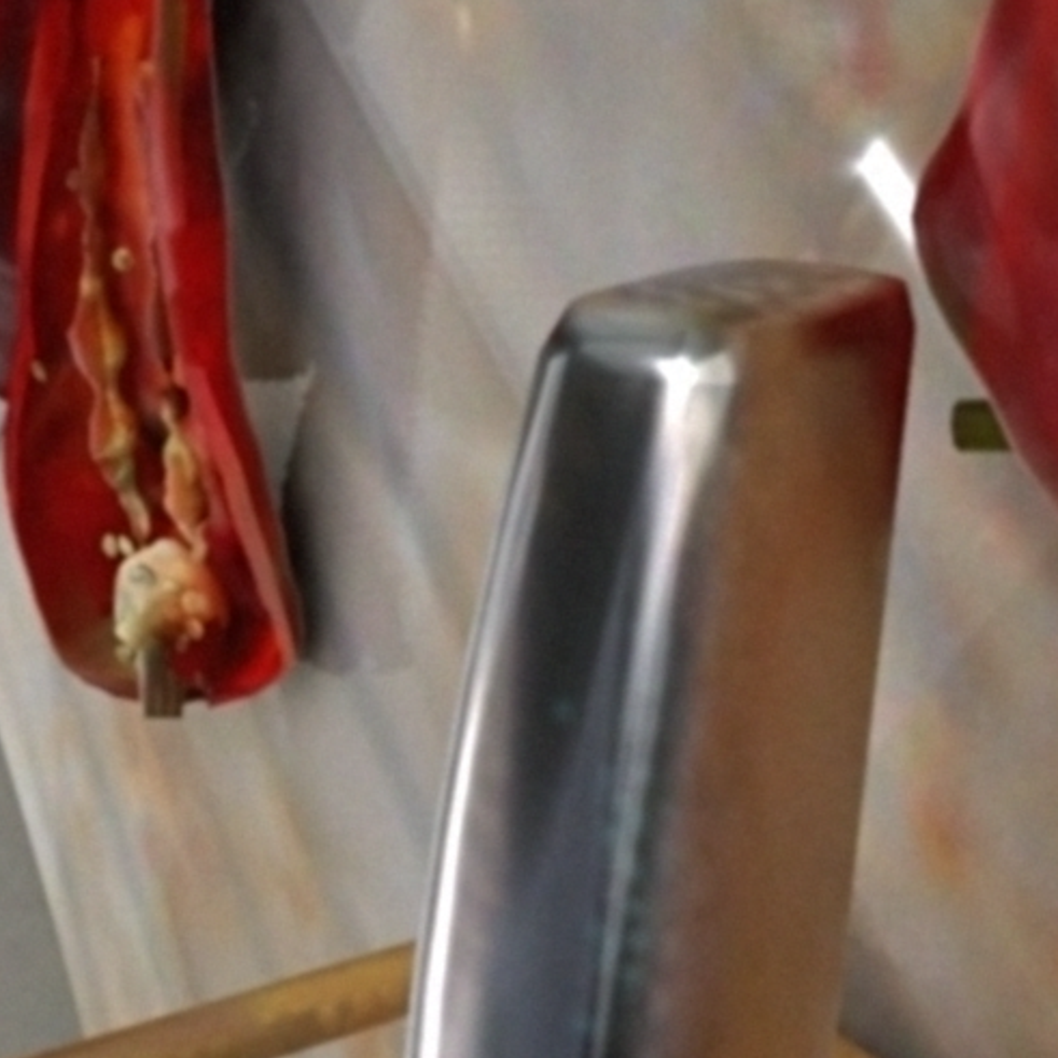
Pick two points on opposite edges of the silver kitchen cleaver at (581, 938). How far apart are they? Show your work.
Real size: about 2.5 cm
Edges: (420, 920), (841, 969)
Size in the image = sqrt((841 - 420)^2 + (969 - 920)^2) = 424 px
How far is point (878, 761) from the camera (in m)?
0.219
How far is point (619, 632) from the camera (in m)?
0.104
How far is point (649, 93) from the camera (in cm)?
23.7
